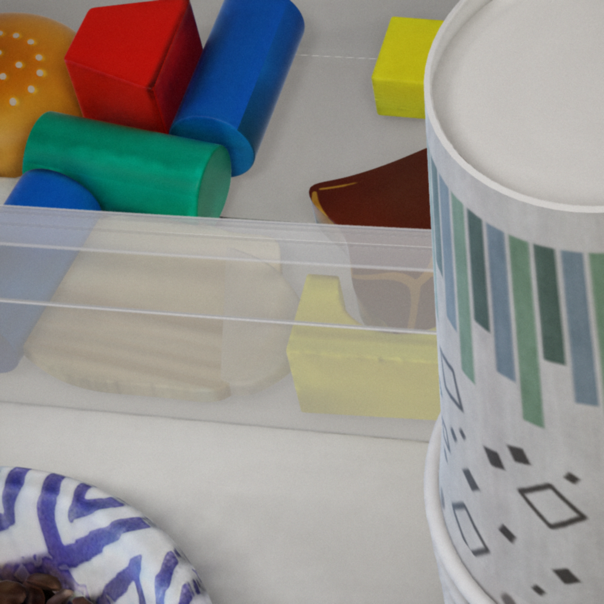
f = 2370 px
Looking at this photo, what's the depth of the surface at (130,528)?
643 mm
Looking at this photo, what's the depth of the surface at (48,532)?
660 mm
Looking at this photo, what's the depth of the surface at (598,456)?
384 mm
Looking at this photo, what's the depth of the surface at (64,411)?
724 mm
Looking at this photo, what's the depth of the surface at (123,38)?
760 mm
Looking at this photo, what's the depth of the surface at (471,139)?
364 mm
